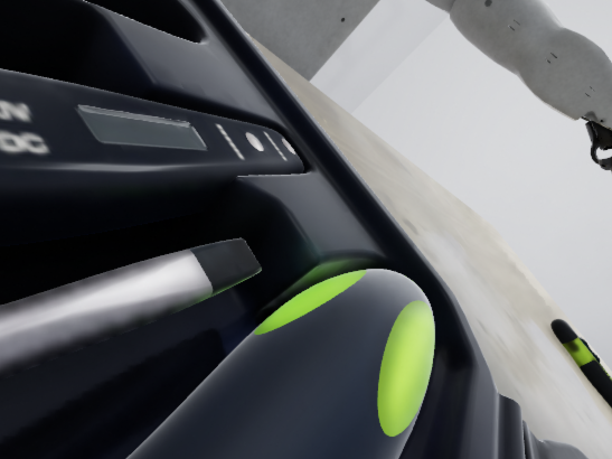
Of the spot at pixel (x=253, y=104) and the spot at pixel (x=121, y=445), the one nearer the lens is the spot at pixel (x=121, y=445).
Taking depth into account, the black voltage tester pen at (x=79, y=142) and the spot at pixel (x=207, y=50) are 58 mm apart.
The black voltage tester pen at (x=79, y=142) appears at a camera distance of 37 mm.
